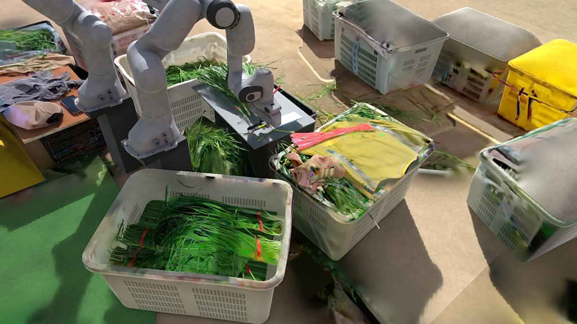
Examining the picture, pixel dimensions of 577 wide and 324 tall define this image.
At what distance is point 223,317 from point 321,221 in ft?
1.75

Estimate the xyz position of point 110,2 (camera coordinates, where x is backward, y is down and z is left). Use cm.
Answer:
(-248.6, -102.8, 114.4)

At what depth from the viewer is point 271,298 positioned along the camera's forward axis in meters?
1.36

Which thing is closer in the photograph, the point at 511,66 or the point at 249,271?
the point at 249,271

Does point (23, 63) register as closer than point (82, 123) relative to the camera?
No

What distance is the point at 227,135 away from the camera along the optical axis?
189.4 cm

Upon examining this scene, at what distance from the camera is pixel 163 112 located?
1484 millimetres

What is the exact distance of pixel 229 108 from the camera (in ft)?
6.48

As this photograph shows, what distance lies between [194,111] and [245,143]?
407 mm

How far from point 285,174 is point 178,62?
1.32m

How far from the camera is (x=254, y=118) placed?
1.93 m

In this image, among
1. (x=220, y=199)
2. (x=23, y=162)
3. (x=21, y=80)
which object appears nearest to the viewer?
(x=220, y=199)

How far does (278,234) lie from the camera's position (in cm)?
151.0

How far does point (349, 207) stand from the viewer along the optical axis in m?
1.47

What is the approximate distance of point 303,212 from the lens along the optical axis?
1.67 m

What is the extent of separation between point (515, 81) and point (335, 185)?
5.131 ft

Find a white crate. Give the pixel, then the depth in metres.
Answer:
(350, 230), 1.559 metres

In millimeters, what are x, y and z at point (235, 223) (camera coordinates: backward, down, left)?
(-1522, 241, 208)
